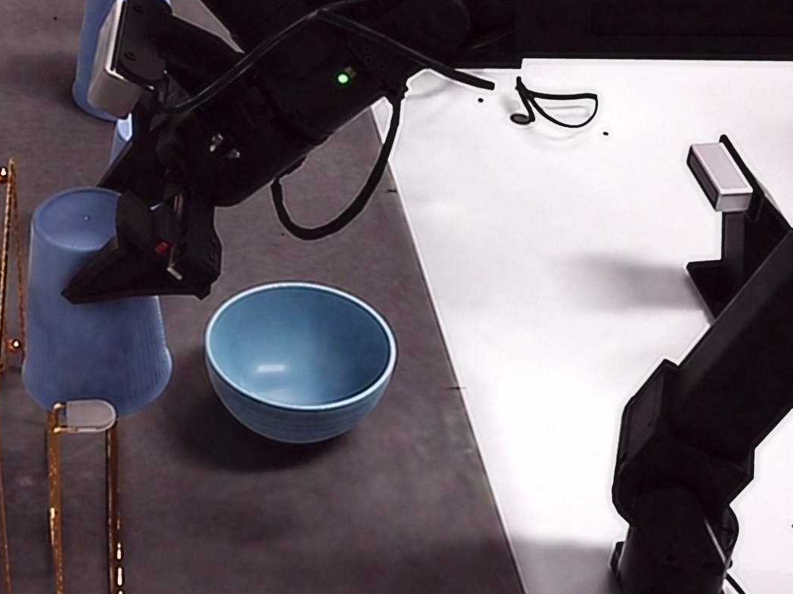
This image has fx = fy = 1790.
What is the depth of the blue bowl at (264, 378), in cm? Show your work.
True size ≈ 11.8 cm
Edge pixels: (206, 363), (394, 363)
Apparent size = 394 − 206 = 188 px
Depth = focal length × true size ÷ apparent size = 1790 × 11.8 ÷ 188 = 112.4 cm
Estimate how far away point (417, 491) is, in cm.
111.1
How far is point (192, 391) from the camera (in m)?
1.162
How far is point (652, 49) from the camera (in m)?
0.808
